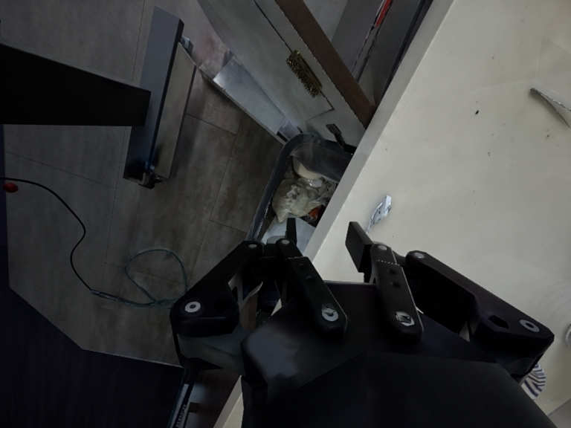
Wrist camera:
Q: Teleop check: in the wrist view, should I jog up or down to line up with the open cabinet door seen at (272, 52), and how far? Roughly is fine.
A: up 0.17 meters
Q: Where's point (562, 40) relative to the claw, left or right?
A: right
Q: to reach point (276, 33) the gripper should move how much each direction in its frame
Roughly is fine.
A: left 0.04 meters, up 0.18 meters, forward 0.15 meters
Q: The open cabinet door seen at (272, 52) - right of the hand or not?
A: no
